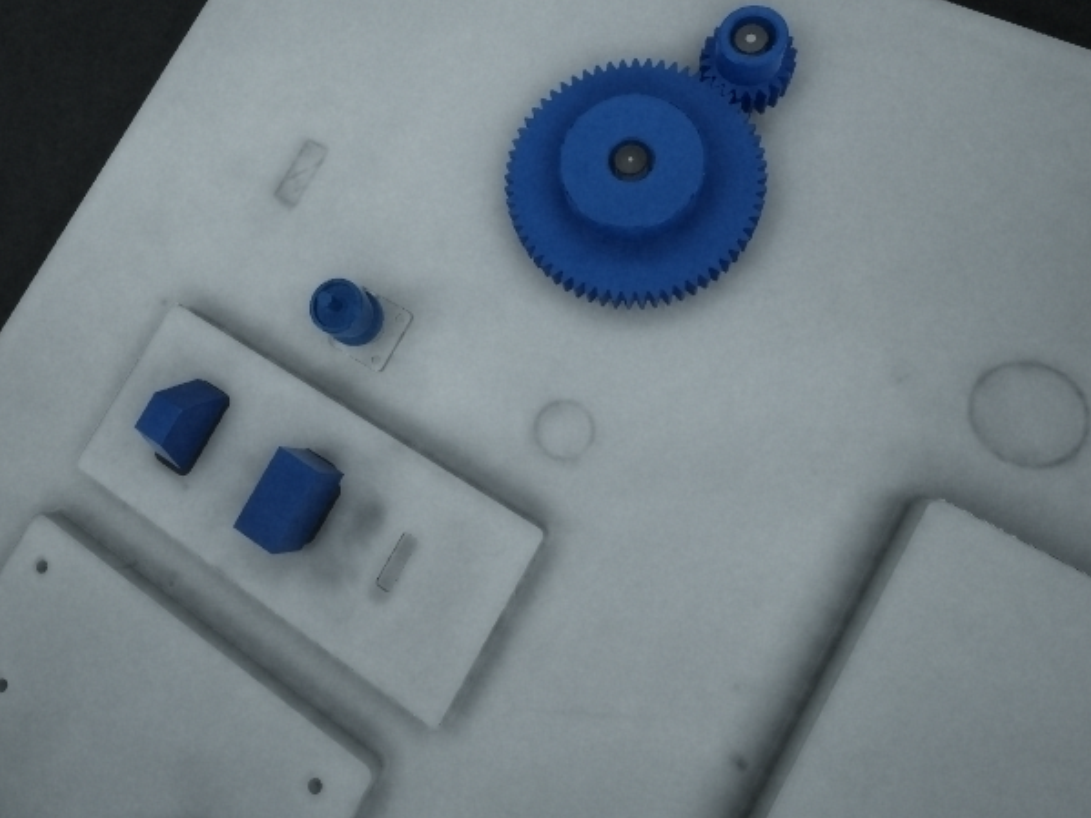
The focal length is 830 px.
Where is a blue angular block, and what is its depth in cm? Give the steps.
Position in the image: (290, 483)
Edges: (262, 546), (315, 455)
Span in pixels = √((315 − 262)² + (546 − 455)²) = 105 px
Actual span ≈ 2.4 cm
Distance = focal length × actual span ÷ span in pixels = 830 × 2.4 ÷ 105 = 19.0 cm
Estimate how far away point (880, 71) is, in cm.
20.4
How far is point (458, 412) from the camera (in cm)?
21.0
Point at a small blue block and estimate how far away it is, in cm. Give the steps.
Position in the image: (188, 403)
Edges: (156, 453), (201, 379)
Span in pixels = √((201 − 156)² + (453 − 379)²) = 87 px
Actual span ≈ 2.1 cm
Distance = focal length × actual span ÷ span in pixels = 830 × 2.1 ÷ 87 = 20.0 cm
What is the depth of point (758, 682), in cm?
18.1
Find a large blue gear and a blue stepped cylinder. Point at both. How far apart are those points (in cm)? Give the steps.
Large blue gear: pixel (574, 224), depth ≈ 20.3 cm
Blue stepped cylinder: pixel (336, 310), depth ≈ 19.3 cm
Offset across the image ≈ 6.1 cm
Depth offset = 20.3 − 19.3 = 1.0 cm
Straight-line distance = √(offset across the image² + depth offset²) = √(6.1² + 1.0²) = 6.2 cm
